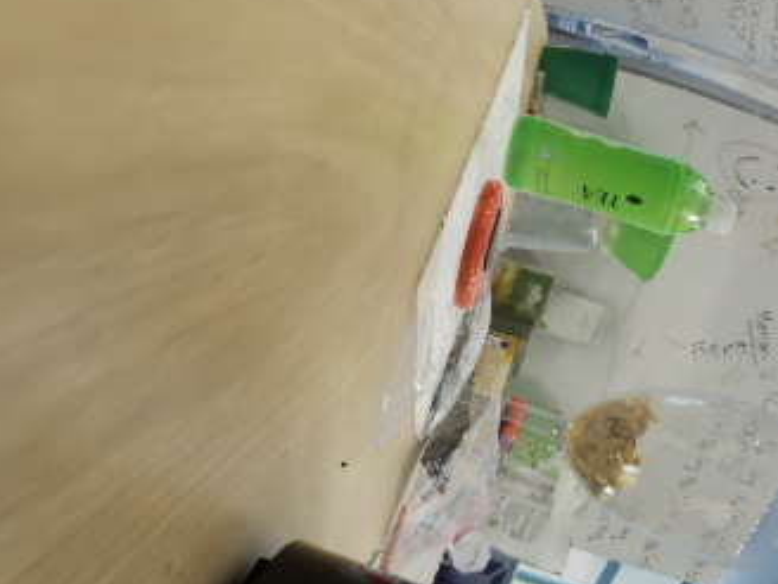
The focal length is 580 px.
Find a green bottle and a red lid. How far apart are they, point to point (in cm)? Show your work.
Green bottle: at (620, 167), depth ≈ 41.9 cm
Red lid: at (482, 214), depth ≈ 35.3 cm
Offset in the image plane ≈ 15.5 cm
Depth offset = 41.9 - 35.3 = 6.6 cm
Distance = √(offset in the image plane² + depth offset²) = √(15.5² + 6.6²) = 16.8 cm
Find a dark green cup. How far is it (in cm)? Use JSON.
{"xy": [577, 86], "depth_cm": 54.2}
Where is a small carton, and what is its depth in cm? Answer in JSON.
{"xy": [527, 300], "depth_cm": 69.9}
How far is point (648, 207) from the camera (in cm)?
41.9
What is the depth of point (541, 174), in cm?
44.7
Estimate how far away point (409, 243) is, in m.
0.223
